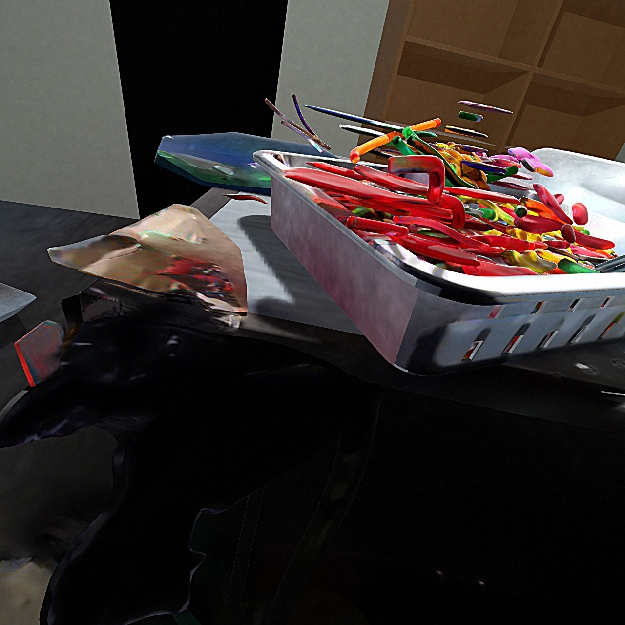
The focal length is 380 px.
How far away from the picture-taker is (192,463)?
0.283 meters

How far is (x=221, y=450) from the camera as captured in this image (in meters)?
0.286

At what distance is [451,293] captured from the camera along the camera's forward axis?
0.173m

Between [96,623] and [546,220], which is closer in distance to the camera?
[546,220]

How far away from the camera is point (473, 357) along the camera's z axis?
23.7 cm

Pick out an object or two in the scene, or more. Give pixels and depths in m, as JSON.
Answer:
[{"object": "beige crumpled paper", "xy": [172, 237], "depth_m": 0.334}, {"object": "red-pink artificial flower", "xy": [547, 198], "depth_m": 0.242}, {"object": "white plastic craft tray", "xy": [418, 293], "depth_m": 0.202}, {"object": "red petal", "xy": [480, 193], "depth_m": 0.237}, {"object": "black plastic bag", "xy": [211, 389], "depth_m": 0.251}, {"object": "lilac craft flower", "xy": [532, 165], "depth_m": 0.312}]

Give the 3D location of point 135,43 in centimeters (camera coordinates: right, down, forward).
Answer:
(-25.3, -38.3, 54.9)

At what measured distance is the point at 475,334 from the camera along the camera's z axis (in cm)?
22.0

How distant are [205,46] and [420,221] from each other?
829 mm

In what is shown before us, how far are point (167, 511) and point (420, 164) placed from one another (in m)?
0.313

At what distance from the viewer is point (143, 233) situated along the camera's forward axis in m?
0.327

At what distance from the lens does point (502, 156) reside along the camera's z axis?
1.310ft

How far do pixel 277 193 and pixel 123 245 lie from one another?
0.149 m

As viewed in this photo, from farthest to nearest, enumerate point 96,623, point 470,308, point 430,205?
point 96,623 > point 430,205 > point 470,308

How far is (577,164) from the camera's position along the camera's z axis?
0.553 meters

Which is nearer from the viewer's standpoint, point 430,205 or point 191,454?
point 430,205

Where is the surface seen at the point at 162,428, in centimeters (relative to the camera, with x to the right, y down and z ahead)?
(-9.9, 7.6, 25.3)
